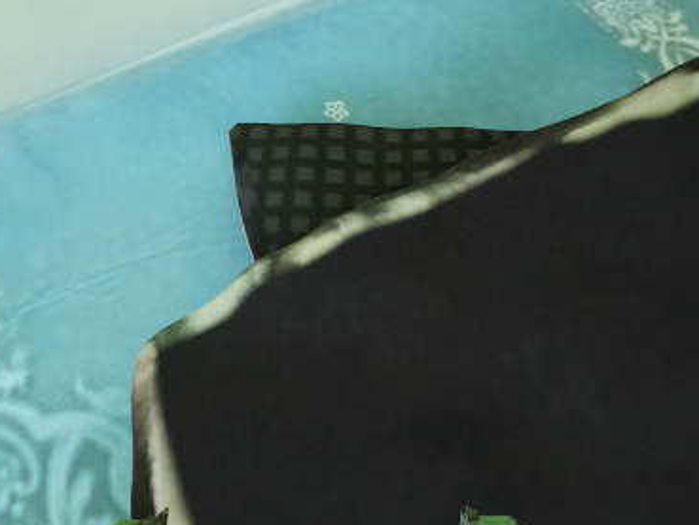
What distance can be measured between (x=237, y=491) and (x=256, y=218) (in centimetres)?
14.2

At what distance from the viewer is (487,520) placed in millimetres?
60

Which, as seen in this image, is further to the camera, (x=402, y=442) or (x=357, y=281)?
(x=357, y=281)

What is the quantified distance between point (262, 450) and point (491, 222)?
0.422ft

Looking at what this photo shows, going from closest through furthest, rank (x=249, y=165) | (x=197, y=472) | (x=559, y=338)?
1. (x=197, y=472)
2. (x=559, y=338)
3. (x=249, y=165)

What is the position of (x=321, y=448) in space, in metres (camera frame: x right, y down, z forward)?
(-0.011, 0.064, 0.129)

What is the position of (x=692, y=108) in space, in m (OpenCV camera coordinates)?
(0.153, -0.069, 0.176)

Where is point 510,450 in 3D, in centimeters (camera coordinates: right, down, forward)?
(5.5, 6.5, 13.3)

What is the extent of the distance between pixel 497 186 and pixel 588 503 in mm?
123

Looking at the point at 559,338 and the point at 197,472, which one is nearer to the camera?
the point at 197,472

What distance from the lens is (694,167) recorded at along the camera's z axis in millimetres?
168

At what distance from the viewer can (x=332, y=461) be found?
12.7 centimetres

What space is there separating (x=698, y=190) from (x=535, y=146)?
0.067 meters

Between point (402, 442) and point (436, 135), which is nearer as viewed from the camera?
point (402, 442)

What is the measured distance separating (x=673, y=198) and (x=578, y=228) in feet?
0.137

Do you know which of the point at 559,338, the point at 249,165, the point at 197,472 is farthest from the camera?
the point at 249,165

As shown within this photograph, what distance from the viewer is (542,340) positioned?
5.75 inches

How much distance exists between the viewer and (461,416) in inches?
5.35

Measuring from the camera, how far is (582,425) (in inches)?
5.37

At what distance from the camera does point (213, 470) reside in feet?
0.413

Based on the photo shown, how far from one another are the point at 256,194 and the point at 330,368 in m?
0.129

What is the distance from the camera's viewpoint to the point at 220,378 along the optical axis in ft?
0.458

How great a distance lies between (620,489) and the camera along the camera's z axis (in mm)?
129
